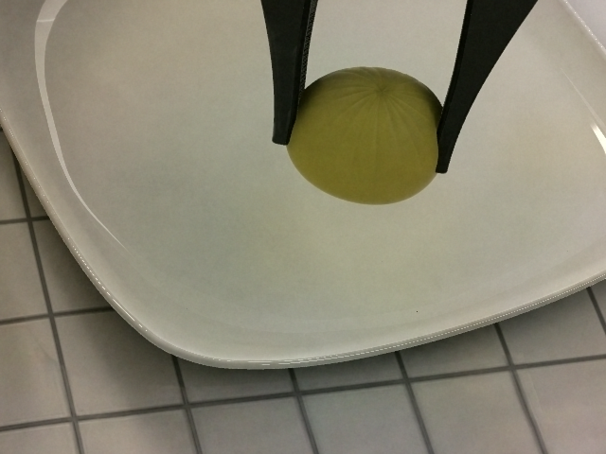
### From where the camera stands, is the surface at (322, 189) or the surface at (192, 53) closer?
surface at (322, 189)

### Please report the distance between the lens and the surface at (284, 316). (in mm) Just the number.
854

### The surface at (9, 134) and the surface at (20, 177): distance? (in mm) Just the number.
22

